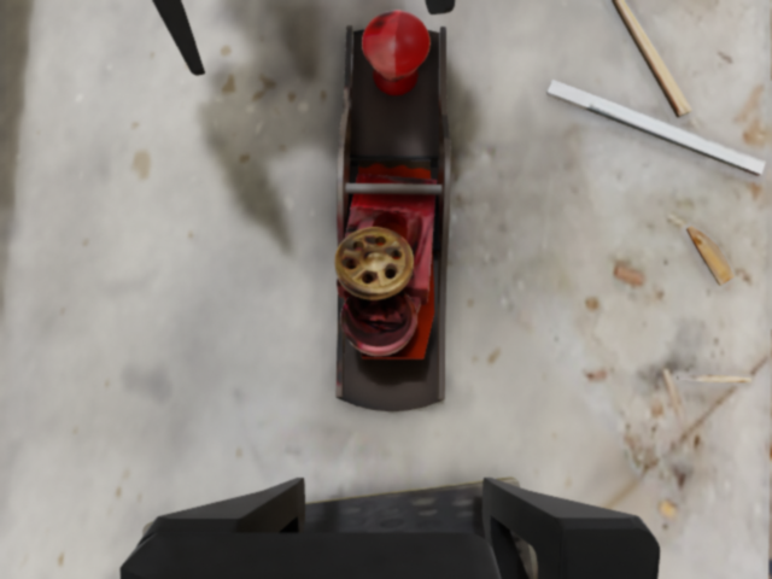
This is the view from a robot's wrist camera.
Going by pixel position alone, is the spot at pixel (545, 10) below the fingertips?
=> No.
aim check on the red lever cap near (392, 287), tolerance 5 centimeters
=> no
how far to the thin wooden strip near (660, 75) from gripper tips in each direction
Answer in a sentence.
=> The hand-frame displacement from the fingertips to the thin wooden strip near (660, 75) is 13.3 centimeters to the right, 15.4 centimeters up and 12.6 centimeters forward.
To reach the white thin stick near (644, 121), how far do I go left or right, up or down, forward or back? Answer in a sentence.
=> The arm brings its fingertips to the white thin stick near (644, 121) by translating the gripper 12.3 centimeters to the right, 13.2 centimeters up and 11.7 centimeters forward.
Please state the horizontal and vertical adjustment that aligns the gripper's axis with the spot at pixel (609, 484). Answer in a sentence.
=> The sideways and vertical offset from the gripper's axis to the spot at pixel (609, 484) is 9.8 centimeters to the right and 3.1 centimeters down.
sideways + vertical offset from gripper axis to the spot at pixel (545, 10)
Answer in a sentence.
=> Getting the TCP in line with the spot at pixel (545, 10) takes 7.9 centimeters to the right and 18.8 centimeters up.
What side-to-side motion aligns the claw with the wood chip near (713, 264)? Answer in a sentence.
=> The left-right offset of the wood chip near (713, 264) with respect to the end effector is 15.1 centimeters to the right.
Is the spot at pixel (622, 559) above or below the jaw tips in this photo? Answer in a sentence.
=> In the photo, the spot at pixel (622, 559) is below the jaw tips.
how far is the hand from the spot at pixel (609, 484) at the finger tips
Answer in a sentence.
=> Measured at the fingertips, my distance to the spot at pixel (609, 484) is 12.1 centimeters.
